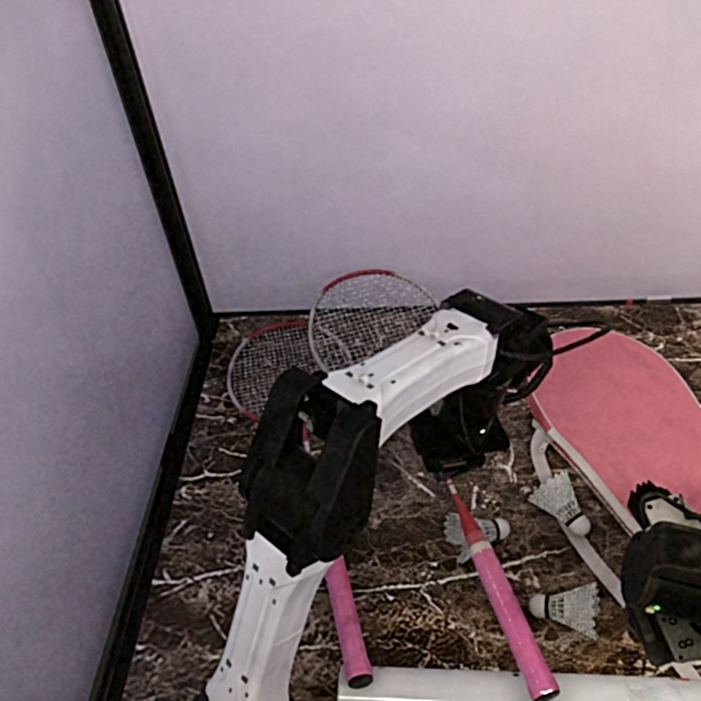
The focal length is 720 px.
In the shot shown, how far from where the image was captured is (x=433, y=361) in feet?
1.991

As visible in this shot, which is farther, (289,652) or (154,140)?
(154,140)

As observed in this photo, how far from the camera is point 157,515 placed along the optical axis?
1061 mm

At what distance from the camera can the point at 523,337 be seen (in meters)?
0.684

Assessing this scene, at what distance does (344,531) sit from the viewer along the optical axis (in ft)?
1.842

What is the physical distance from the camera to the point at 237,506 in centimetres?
101.1

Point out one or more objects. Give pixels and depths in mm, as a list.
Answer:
- white shuttlecock (574, 524): 919 mm
- pink badminton racket (539, 688): 687 mm

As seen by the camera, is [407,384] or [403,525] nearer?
[407,384]

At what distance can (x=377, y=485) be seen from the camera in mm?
1015

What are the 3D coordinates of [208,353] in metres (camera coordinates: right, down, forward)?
(-0.257, 0.006, 1.311)

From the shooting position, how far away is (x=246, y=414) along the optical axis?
1.086 m

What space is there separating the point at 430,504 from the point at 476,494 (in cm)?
6.6

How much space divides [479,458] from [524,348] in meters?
0.174

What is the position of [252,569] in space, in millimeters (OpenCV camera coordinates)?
(-80, 179, 592)

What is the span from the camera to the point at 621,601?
0.861 metres

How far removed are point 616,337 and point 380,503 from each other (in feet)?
1.523

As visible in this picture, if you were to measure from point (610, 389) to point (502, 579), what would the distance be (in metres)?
0.416

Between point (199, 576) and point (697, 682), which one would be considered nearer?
point (697, 682)
